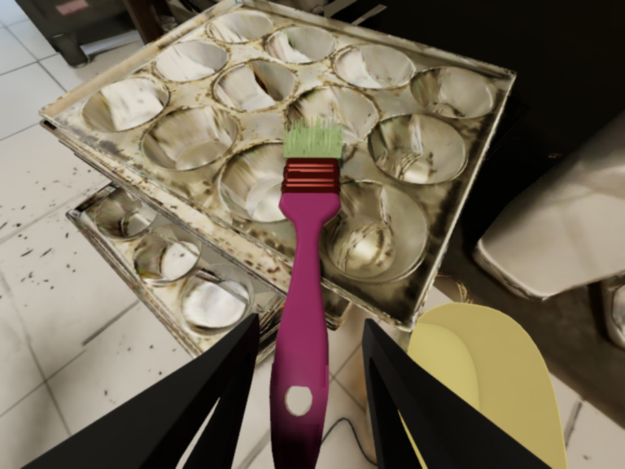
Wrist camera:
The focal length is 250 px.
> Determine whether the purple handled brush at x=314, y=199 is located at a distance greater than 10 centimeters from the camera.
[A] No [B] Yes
B
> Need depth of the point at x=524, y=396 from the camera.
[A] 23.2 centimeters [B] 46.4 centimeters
A
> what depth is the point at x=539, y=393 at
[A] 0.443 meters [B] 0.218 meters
B
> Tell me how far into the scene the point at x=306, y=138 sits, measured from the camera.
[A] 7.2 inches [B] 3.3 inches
A
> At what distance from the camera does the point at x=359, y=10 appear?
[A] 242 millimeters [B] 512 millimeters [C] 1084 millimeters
B
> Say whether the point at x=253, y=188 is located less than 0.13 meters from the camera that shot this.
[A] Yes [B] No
B
